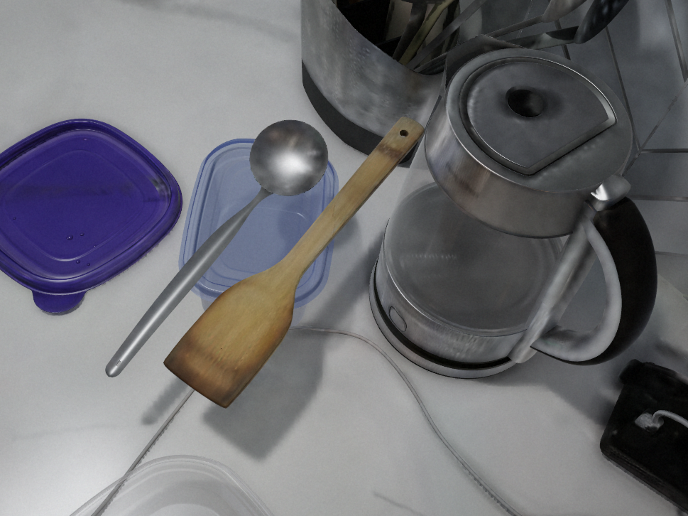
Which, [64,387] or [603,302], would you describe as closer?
[64,387]

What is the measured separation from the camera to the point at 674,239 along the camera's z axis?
2.217 feet

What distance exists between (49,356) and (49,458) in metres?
0.084

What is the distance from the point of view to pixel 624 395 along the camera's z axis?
0.621m

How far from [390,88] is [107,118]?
0.288 metres

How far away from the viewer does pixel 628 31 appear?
1.962ft

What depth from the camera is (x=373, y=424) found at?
606 millimetres

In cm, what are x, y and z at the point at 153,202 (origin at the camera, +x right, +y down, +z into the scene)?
(-17.6, -5.1, 69.2)

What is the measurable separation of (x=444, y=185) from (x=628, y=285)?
5.12 inches

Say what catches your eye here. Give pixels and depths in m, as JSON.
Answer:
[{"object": "wooden spatula", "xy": [243, 335], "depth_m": 0.540}, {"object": "glass electric kettle", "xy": [498, 178], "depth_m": 0.451}, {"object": "purple lid", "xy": [70, 242], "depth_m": 0.661}, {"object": "silver ladle", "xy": [299, 152], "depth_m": 0.633}, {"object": "cord", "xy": [481, 480], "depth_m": 0.583}]

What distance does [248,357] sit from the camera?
53.1 centimetres

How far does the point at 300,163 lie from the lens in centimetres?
63.2

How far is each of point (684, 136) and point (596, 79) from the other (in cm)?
15.2

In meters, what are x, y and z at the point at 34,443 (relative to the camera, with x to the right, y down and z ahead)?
(-0.234, 0.140, 0.568)

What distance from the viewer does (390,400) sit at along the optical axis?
24.36 inches

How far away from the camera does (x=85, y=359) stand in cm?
60.7

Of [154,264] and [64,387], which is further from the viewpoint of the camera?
[154,264]

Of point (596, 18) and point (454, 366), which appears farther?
point (454, 366)
